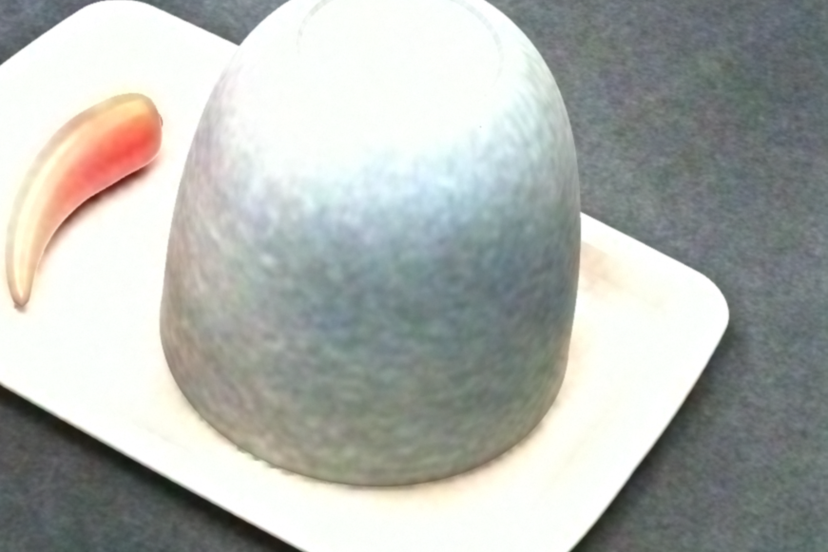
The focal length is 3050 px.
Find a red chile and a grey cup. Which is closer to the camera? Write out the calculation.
Red chile: pixel (104, 147), depth ≈ 80.6 cm
Grey cup: pixel (408, 197), depth ≈ 69.7 cm
Depths: 69.7 < 80.6
Closer to the camera: grey cup
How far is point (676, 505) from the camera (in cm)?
75.3
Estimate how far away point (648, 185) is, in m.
0.837
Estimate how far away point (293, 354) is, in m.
0.724
